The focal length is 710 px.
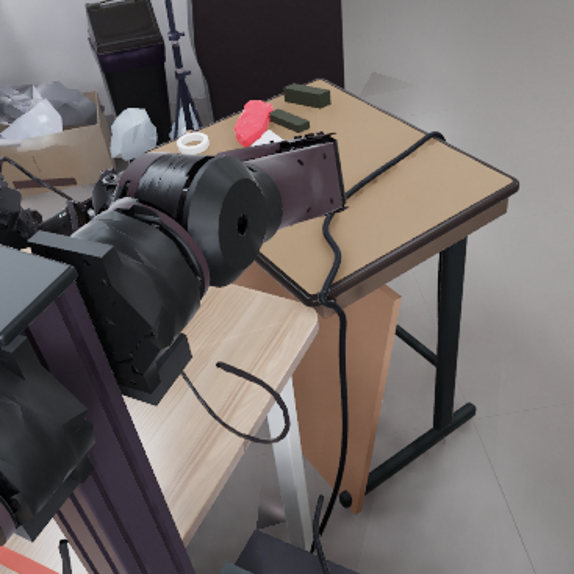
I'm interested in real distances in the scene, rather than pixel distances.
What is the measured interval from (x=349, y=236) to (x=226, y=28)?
4.651ft

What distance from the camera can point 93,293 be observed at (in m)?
0.448

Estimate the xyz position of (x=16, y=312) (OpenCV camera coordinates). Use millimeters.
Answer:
(-145, 13, 385)

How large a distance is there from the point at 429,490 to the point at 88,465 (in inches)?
54.69

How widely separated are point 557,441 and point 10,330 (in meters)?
1.662

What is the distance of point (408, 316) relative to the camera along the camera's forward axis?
214.8 centimetres

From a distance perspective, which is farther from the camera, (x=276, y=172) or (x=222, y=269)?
(x=276, y=172)

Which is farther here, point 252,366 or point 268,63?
point 268,63

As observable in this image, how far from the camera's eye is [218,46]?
7.941 feet

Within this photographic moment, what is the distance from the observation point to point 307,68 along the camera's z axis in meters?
2.547

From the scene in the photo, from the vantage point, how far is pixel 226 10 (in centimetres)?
235.0

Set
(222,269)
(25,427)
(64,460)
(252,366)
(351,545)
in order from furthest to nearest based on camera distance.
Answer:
(351,545) > (252,366) > (222,269) > (64,460) > (25,427)

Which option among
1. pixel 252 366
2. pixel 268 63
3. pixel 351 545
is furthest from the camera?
pixel 268 63

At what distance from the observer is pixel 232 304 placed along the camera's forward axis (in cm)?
117.6

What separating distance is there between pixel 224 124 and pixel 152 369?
46.62 inches

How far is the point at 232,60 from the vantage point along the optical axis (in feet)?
8.082

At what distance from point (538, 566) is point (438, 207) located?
84.8 centimetres

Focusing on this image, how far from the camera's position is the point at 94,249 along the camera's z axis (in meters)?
0.424

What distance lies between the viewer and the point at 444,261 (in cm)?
140.1

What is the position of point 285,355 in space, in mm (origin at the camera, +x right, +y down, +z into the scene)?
(-2, 104, 1079)

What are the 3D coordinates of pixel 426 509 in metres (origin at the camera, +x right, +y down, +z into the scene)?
(0.330, 0.525, 1.669)

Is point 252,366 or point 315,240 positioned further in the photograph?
point 315,240

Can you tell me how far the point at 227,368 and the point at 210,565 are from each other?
1.242 metres
